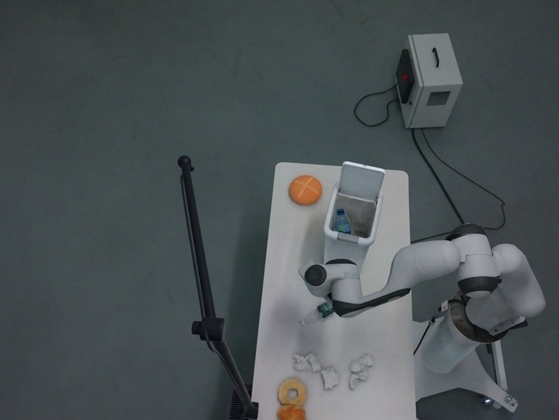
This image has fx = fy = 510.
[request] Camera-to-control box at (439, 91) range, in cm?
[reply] I'd say 309 centimetres.
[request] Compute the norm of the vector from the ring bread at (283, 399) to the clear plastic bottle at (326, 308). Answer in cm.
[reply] Just about 37 centimetres.
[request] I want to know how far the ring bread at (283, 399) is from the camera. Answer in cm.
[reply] It's 186 centimetres away.
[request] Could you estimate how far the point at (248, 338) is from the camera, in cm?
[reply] 276 centimetres, roughly.
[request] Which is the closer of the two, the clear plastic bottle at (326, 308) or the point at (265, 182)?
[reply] It's the clear plastic bottle at (326, 308).
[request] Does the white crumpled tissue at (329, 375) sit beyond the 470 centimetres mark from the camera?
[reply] Nope.
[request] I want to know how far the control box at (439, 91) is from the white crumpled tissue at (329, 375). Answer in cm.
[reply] 195 centimetres or so.
